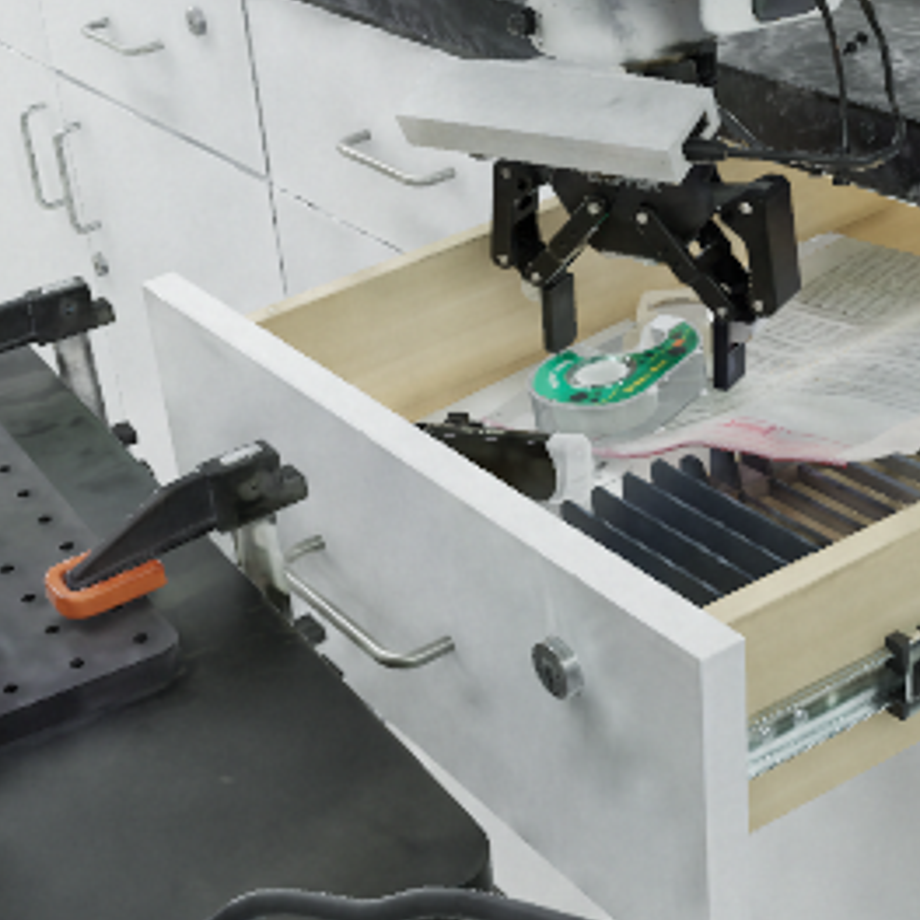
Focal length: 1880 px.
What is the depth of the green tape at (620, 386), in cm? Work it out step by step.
Physical size ≈ 8.6 cm
Edges: (535, 416), (702, 359)
Apparent size = sqrt((702 - 535)^2 + (416 - 359)^2) = 176 px
Distance = focal length * physical size / apparent size = 1880 * 8.6 / 176 = 91.9 cm
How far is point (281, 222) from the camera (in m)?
1.444
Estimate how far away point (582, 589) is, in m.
0.653
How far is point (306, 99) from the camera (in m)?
1.334
